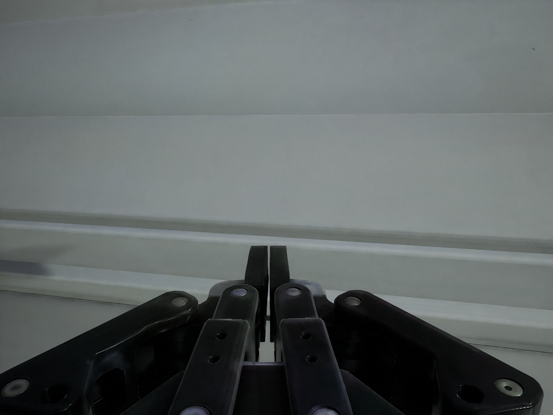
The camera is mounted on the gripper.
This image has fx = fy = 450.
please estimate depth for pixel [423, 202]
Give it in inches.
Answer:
9.2in.
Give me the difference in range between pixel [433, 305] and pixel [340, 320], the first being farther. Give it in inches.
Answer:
5.3in.
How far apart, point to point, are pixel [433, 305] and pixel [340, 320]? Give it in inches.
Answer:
6.2in.
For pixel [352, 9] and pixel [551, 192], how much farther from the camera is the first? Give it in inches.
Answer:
5.1in.
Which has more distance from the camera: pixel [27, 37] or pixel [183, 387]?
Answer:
Pixel [27, 37].
